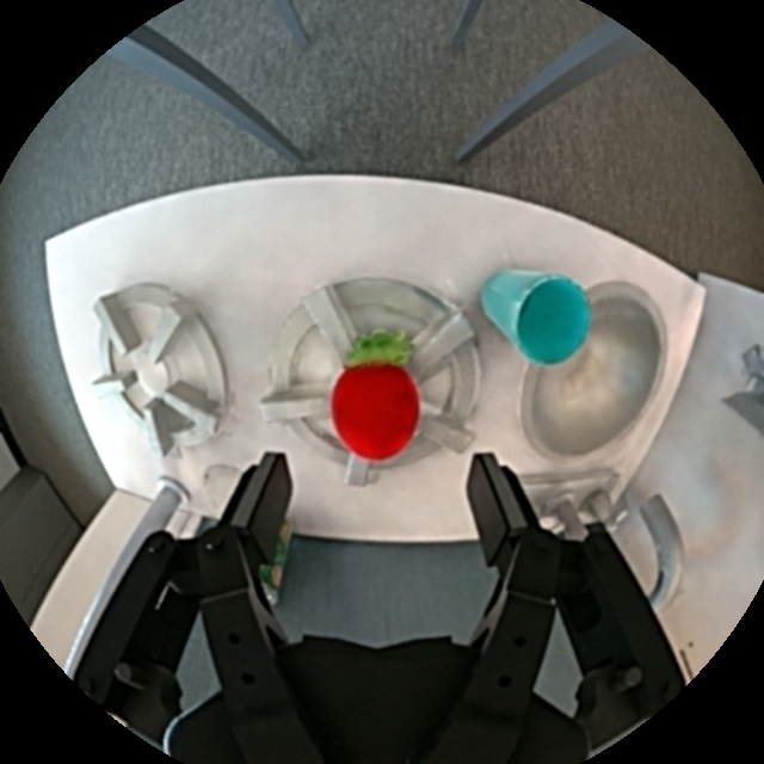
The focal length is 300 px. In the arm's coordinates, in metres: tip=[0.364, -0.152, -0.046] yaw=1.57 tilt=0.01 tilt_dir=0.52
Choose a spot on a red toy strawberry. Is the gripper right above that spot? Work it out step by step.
Red toy strawberry: at (382, 408)
Going straight down, the gripper lands at: (379, 426)
Offset right in the image ~ 0.002 m
Offset up in the image ~ 0.008 m
Image right, in the arm's axes = (cos(yaw), sin(yaw)) = (cos(1.57), sin(1.57)) = (0.001, 1.000)
Image up, in the arm's axes = (-sin(yaw), cos(yaw)) = (-1.000, 0.001)
Move = offset right * image right + offset up * image up = 0.002 * (0.001, 1.000) + 0.008 * (-1.000, 0.001) = (-0.008, 0.002) m
Target = tip + move = (0.364, -0.152) + (-0.008, 0.002) = (0.356, -0.150) m
Distance to move = sqrt((-0.008)**2 + 0.002**2) = 0.008 m
Lined up (within 0.02 m)? 0.008 < 0.02, so yes
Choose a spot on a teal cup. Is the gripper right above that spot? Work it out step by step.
Teal cup: at (549, 334)
Going straight down, the gripper lands at: (379, 426)
Offset right in the image ~ 0.087 m
Offset up in the image ~ 0.040 m
Image right, in the arm's axes = (cos(yaw), sin(yaw)) = (cos(1.57), sin(1.57)) = (0.001, 1.000)
Image up, in the arm's axes = (-sin(yaw), cos(yaw)) = (-1.000, 0.001)
Move = offset right * image right + offset up * image up = 0.087 * (0.001, 1.000) + 0.040 * (-1.000, 0.001) = (-0.040, 0.087) m
Target = tip + move = (0.364, -0.152) + (-0.040, 0.087) = (0.324, -0.065) m
Distance to move = sqrt((-0.040)**2 + 0.087**2) = 0.096 m
Lined up (within 0.02 m)? 0.096 >= 0.02, so no
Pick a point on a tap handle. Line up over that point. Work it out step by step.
Tap handle: at (599, 503)
Going straight down, the gripper lands at: (379, 426)
Offset right in the image ~ 0.215 m
Offset up in the image ~ -0.125 m
Image right, in the arm's axes = (cos(yaw), sin(yaw)) = (cos(1.57), sin(1.57)) = (0.001, 1.000)
Image up, in the arm's axes = (-sin(yaw), cos(yaw)) = (-1.000, 0.001)
Move = offset right * image right + offset up * image up = 0.215 * (0.001, 1.000) + (-0.125) * (-1.000, 0.001) = (0.125, 0.215) m
Target = tip + move = (0.364, -0.152) + (0.125, 0.215) = (0.489, 0.063) m
Distance to move = sqrt(0.125**2 + 0.215**2) = 0.249 m
Lined up before moving (within 0.02 m)? 0.249 >= 0.02, so no
